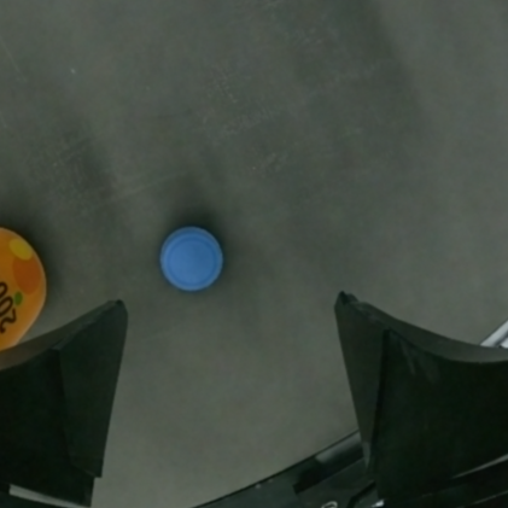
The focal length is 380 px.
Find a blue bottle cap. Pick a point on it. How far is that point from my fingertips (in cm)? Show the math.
Where the fingertips would meet: at (226, 295), depth ≈ 13.8 cm
Blue bottle cap: at (202, 258), depth ≈ 19.5 cm
Ahead = object depth - fingertip depth = 19.5 - 13.8 = 5.7 cm
Right of the fingertips ≈ -1.4 cm
Down from the fingertips ≈ -0.7 cm
Distance = sqrt(ahead^2 + right^2 + down^2) = sqrt(5.7^2 + (-1.4)^2 + (-0.7)^2) = 5.9 cm
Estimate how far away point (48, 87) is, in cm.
18.3
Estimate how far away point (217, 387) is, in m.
0.221
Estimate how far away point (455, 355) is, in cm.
6.7
